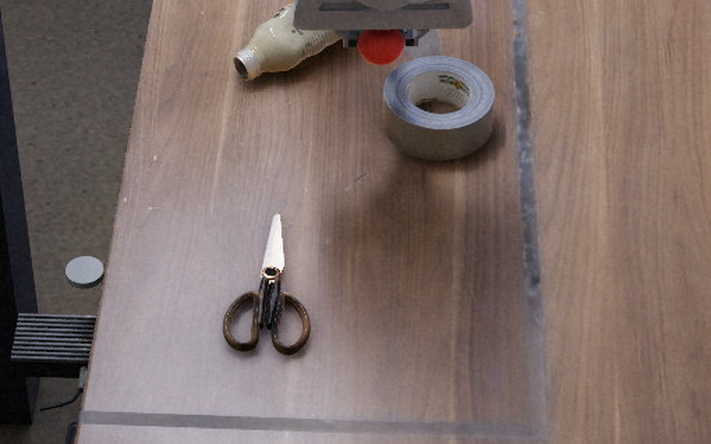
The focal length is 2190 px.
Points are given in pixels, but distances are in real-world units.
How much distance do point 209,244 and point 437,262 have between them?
259 mm

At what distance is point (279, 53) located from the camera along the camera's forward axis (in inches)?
104.74

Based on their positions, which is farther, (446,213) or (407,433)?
(446,213)

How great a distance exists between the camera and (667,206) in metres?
2.545

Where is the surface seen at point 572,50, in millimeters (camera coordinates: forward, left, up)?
(2743, -271, 215)

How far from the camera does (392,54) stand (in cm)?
246.7

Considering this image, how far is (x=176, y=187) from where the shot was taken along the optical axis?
2555 mm

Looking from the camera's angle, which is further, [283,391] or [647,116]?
[647,116]

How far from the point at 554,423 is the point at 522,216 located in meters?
0.313

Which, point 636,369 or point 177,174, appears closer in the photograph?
point 636,369

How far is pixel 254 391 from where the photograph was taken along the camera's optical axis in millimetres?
2331

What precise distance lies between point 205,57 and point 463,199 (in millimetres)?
399

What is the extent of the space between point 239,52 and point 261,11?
0.135m

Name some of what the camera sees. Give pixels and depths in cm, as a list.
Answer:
- grey duct tape (442, 73): 263.7 cm

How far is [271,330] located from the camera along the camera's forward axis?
7.818 ft

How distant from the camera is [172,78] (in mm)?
2692

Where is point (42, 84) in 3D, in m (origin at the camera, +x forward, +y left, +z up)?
(4.001, 0.571, 0.252)

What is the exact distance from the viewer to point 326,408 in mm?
2316
